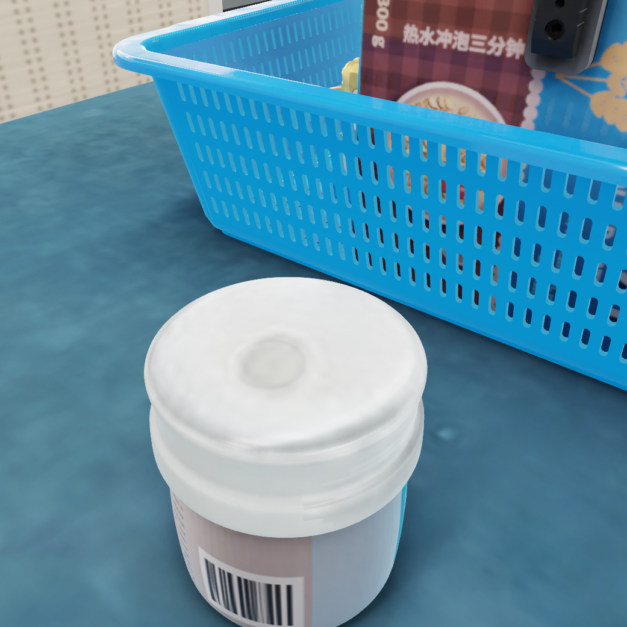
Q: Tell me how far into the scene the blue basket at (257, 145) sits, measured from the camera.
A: 29.7 centimetres.
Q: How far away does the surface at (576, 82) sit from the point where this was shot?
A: 23.3 centimetres.
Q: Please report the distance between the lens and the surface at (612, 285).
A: 23.2 centimetres.
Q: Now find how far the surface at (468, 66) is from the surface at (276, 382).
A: 16.9 centimetres.
